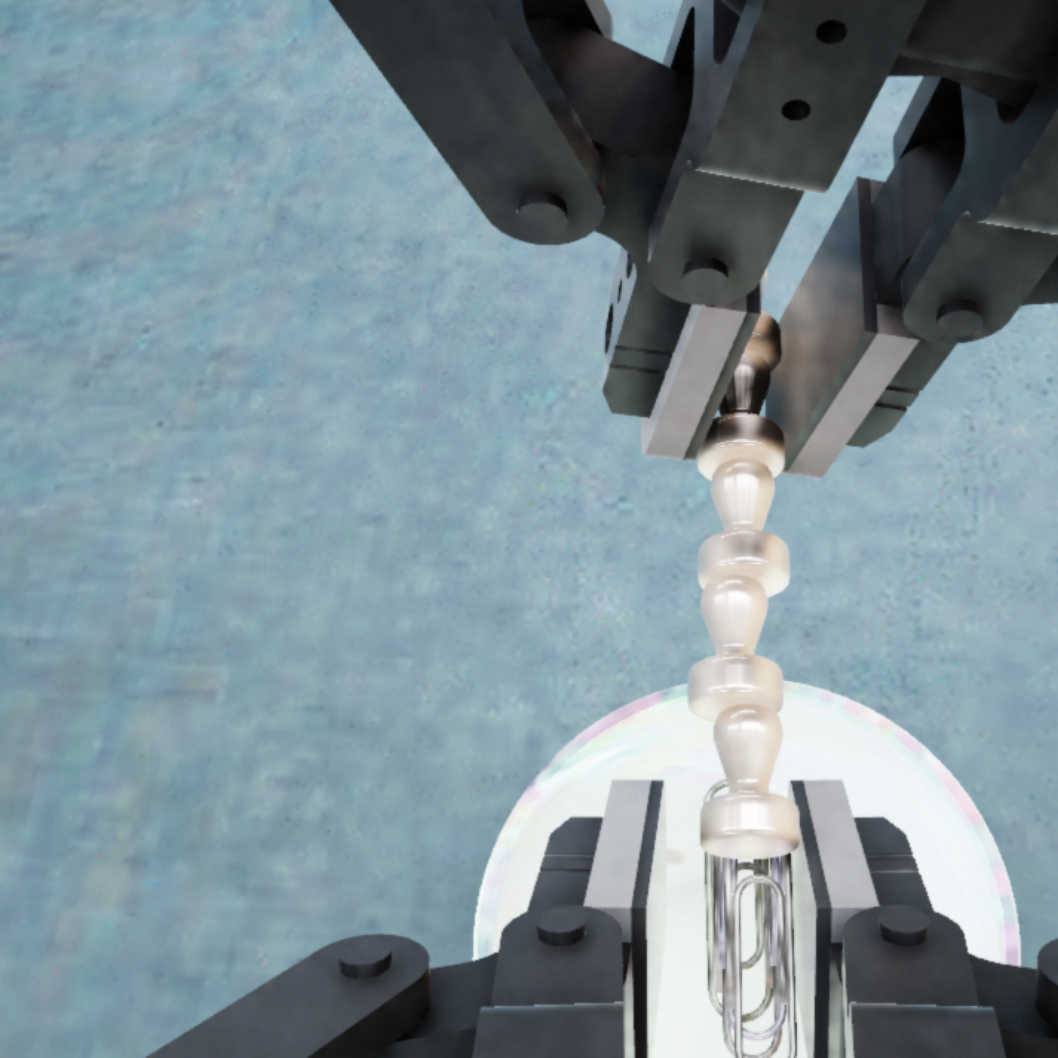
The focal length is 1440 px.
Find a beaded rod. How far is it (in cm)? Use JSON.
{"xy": [754, 828], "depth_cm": 15.9}
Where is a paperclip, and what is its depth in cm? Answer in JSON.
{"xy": [784, 997], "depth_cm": 16.2}
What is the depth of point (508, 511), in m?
0.333
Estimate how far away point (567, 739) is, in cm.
30.9
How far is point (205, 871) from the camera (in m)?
0.296
